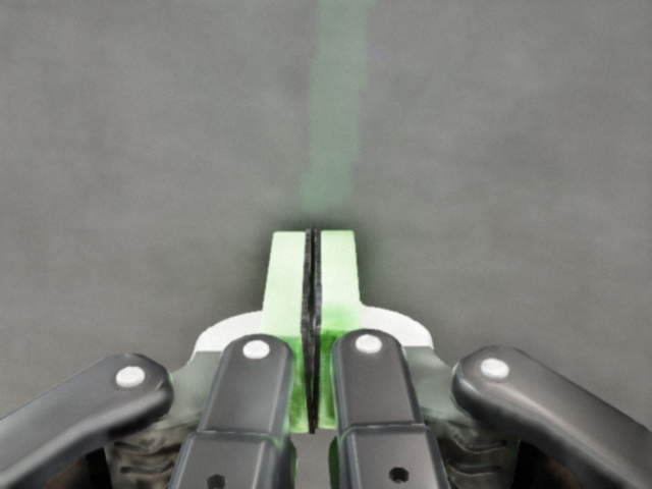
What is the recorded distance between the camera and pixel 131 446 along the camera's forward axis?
0.10 metres

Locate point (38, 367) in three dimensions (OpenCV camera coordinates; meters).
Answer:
(-0.079, 0.034, 0.188)

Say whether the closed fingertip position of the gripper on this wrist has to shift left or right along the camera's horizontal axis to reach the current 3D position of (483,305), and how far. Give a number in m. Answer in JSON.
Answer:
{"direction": "right", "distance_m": 0.037}

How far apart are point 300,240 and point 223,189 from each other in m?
0.02

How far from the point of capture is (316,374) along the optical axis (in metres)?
0.12

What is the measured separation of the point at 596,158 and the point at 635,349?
0.04m

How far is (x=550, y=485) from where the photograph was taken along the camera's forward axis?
4.13 inches

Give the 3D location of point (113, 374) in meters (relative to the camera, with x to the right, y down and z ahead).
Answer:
(-0.032, 0.019, 0.102)

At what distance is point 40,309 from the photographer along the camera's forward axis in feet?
0.58

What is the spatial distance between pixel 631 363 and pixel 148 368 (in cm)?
10.4

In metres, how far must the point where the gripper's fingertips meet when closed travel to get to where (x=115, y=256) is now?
0.05

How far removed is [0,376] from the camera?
0.632ft

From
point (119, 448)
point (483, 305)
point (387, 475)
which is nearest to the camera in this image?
point (387, 475)

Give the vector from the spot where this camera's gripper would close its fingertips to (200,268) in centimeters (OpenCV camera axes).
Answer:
(-2.7, -0.1, 0.9)

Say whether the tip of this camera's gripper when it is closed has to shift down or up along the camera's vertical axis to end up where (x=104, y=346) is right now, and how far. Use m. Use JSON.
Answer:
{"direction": "down", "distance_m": 0.020}

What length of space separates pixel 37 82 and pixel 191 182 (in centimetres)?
3.9

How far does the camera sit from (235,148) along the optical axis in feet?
0.47

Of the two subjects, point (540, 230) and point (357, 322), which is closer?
point (357, 322)

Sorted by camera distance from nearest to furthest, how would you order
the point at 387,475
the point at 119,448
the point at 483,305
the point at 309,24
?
the point at 387,475, the point at 119,448, the point at 309,24, the point at 483,305

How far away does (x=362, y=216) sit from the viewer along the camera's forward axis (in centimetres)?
14.6

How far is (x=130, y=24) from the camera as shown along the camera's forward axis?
13.6cm

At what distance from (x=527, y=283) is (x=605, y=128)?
36 mm

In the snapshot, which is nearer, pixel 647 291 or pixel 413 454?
pixel 413 454

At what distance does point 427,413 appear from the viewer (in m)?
0.10

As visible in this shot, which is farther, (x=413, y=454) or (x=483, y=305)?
(x=483, y=305)

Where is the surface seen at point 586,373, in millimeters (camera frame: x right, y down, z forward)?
(58, 29, 153)

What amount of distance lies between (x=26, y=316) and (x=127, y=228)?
4.4 centimetres
